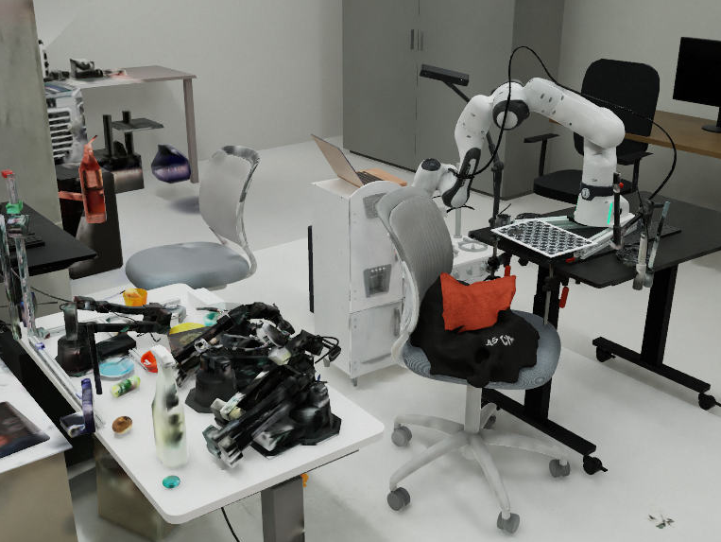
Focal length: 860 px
nearest pick (the grey office chair @ (415, 247), the point at (61, 498)):
the point at (61, 498)
distance between the grey office chair @ (415, 247) and the point at (61, 498):
1.34 metres
the laptop @ (344, 171) camera depth:
3.42 metres
3D dist the black bag @ (474, 362) to the point at (549, 246):
0.51 metres
more distant: the point at (344, 358) or the point at (478, 139):
the point at (344, 358)
camera range to the black bag @ (474, 362):
2.58 metres
